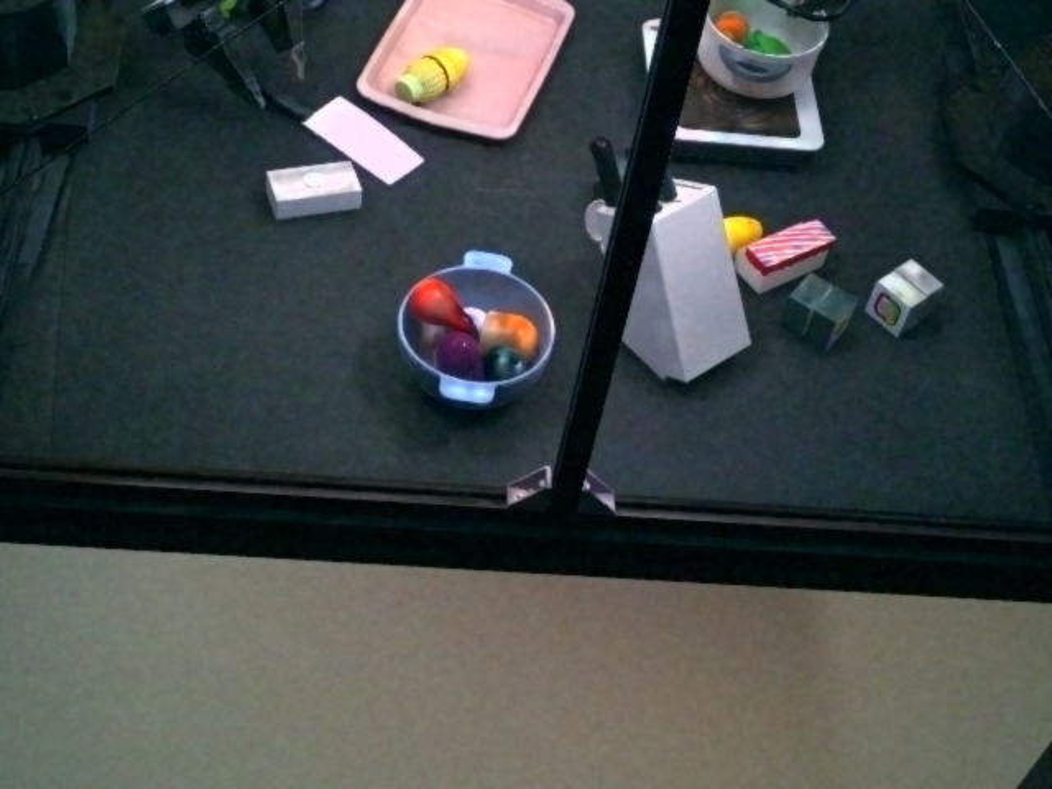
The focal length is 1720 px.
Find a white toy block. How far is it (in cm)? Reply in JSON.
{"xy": [906, 272], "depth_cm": 142.2}
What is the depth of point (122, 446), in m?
1.245
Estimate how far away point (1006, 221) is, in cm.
151.0
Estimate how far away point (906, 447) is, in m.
1.347
